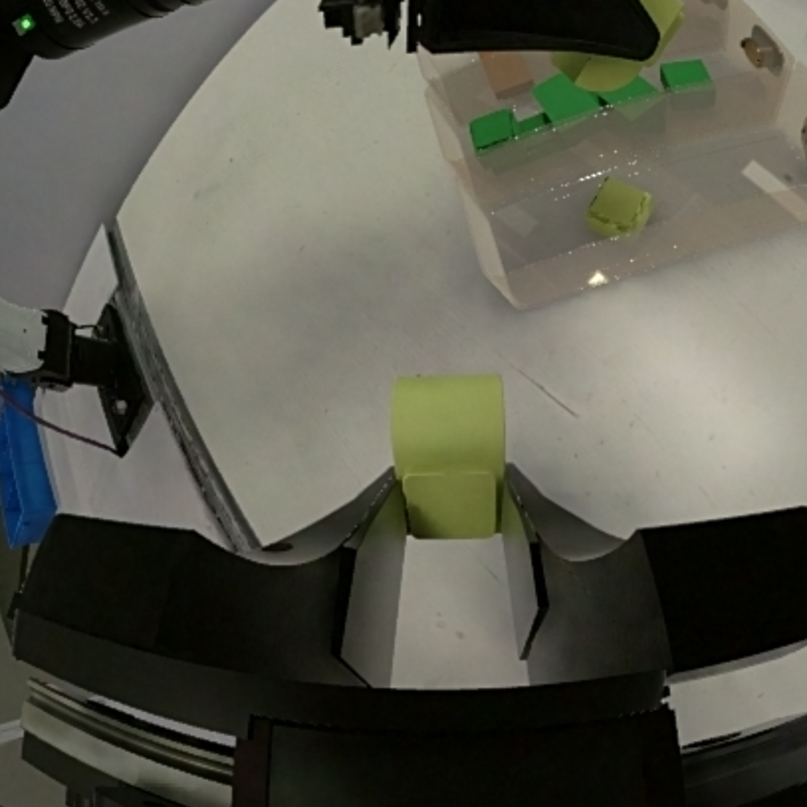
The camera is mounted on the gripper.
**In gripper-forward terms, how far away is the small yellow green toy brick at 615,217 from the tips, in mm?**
about 160mm

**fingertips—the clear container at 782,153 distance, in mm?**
about 299mm

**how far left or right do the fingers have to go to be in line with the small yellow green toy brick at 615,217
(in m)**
right 0.095m

